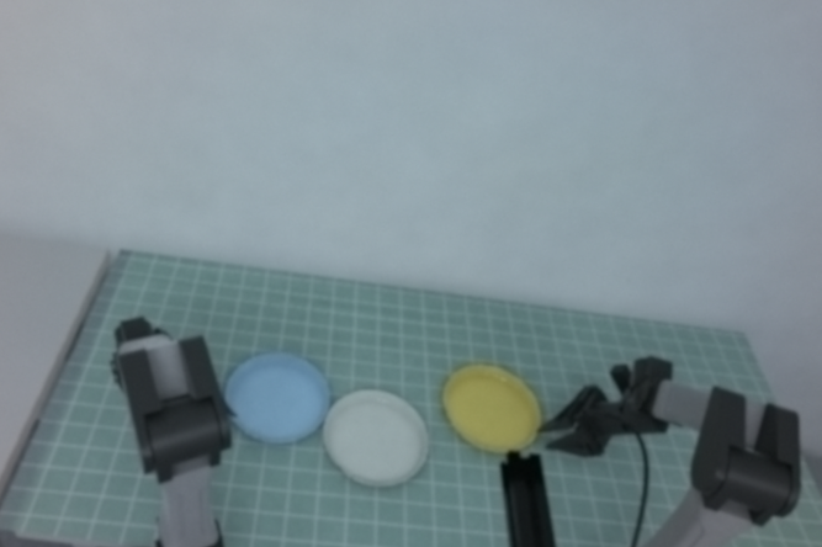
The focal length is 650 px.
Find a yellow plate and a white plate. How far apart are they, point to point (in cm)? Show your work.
Yellow plate: at (487, 401), depth ≈ 123.2 cm
White plate: at (367, 421), depth ≈ 116.1 cm
Gap in the image plane ≈ 22.8 cm
Depth gap = 123.2 − 116.1 = 7.1 cm
Straight-line distance = √(gap in the image plane² + depth gap²) = √(22.8² + 7.1²) = 23.9 cm
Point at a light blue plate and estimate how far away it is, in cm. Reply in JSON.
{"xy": [281, 408], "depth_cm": 115.3}
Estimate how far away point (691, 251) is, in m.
1.307
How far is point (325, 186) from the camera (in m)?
1.228
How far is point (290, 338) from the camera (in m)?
1.269
